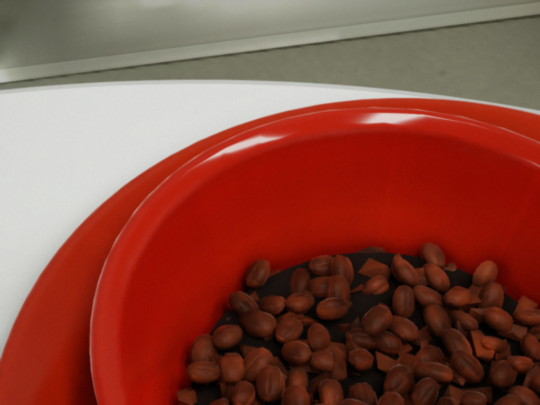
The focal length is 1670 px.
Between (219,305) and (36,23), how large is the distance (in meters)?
1.08

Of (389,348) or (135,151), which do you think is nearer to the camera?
(389,348)

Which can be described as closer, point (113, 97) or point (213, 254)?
point (213, 254)

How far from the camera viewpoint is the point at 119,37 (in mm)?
1558

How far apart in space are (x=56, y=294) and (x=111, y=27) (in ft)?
3.60

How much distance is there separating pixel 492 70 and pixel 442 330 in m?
1.19

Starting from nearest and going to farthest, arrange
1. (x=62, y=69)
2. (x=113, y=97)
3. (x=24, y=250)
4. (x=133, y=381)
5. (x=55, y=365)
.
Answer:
(x=133, y=381) < (x=55, y=365) < (x=24, y=250) < (x=113, y=97) < (x=62, y=69)

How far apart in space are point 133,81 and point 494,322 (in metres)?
0.16

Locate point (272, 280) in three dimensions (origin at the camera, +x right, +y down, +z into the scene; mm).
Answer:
(1, 22, 478)

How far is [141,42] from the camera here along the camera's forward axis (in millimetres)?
1571

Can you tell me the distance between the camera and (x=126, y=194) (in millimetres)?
493

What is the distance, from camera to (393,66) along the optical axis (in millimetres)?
1622

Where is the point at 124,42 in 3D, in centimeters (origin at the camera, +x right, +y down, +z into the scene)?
(-13.7, -15.0, 156.5)

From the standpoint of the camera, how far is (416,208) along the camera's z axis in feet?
1.60

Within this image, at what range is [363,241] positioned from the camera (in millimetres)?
492

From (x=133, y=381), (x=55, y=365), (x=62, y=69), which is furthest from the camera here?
(x=62, y=69)

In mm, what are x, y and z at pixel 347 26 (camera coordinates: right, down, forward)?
(76, -172, 1629)

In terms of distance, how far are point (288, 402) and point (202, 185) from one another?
0.06m

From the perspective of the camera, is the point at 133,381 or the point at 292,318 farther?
the point at 292,318

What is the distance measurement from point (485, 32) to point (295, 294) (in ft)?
4.03

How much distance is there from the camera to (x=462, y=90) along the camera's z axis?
160.9 centimetres

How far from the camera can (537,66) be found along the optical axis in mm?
1641

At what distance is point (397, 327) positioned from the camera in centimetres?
46.4
